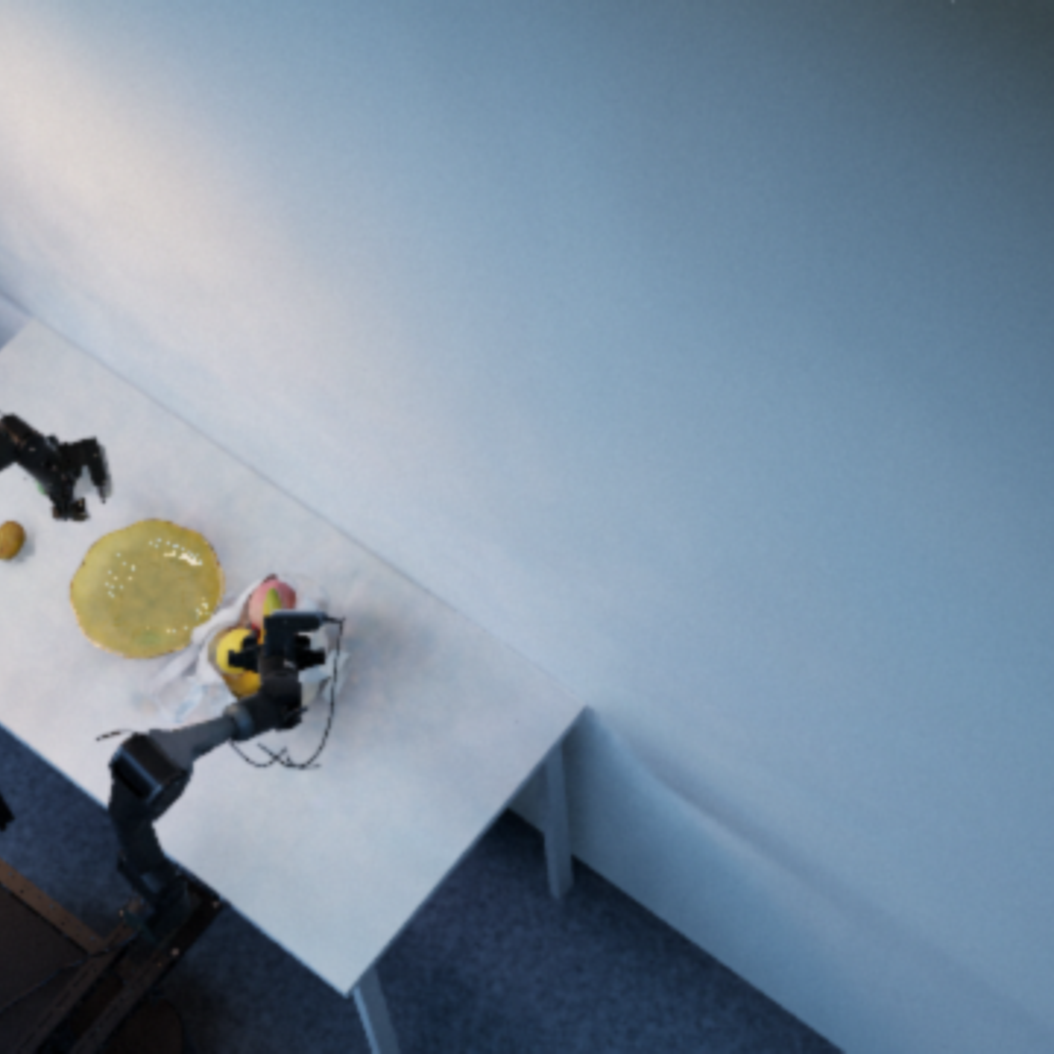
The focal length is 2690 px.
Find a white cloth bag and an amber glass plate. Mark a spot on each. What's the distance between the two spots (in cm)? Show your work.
White cloth bag: at (317, 592), depth ~ 414.4 cm
Amber glass plate: at (147, 569), depth ~ 433.5 cm
Offset in the image plane ~ 27.7 cm
Depth offset = 433.5 - 414.4 = 19.1 cm
Total distance = sqrt(offset in the image plane**2 + depth offset**2) = sqrt(27.7**2 + 19.1**2) = 33.6 cm
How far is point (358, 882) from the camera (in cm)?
405.2
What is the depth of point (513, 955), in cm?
475.3
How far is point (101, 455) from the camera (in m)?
4.15
